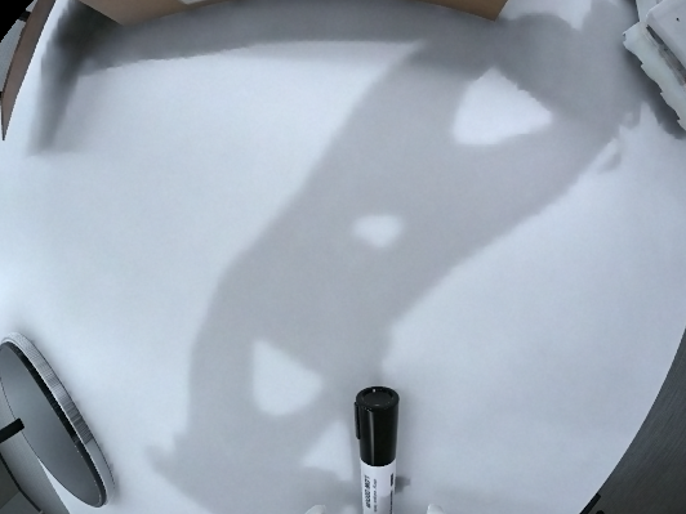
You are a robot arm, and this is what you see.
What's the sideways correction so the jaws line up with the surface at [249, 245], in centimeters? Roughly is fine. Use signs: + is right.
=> -4
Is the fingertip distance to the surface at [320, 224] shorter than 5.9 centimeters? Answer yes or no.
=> no
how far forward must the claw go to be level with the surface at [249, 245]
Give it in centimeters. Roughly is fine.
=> 2
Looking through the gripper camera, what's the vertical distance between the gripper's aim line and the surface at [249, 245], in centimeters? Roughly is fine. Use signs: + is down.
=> -11
